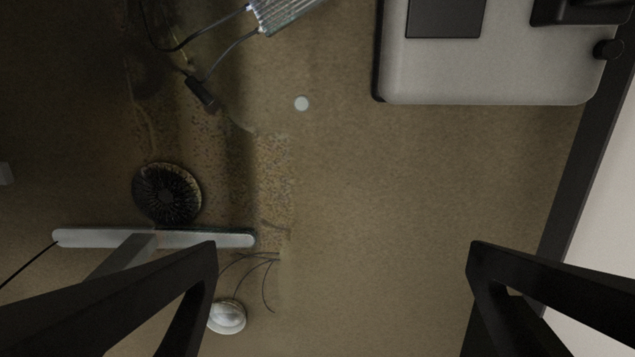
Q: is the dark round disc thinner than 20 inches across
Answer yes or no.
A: yes
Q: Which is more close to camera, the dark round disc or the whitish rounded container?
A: the dark round disc
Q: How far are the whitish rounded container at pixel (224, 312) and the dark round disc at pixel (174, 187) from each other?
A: 20.6 inches
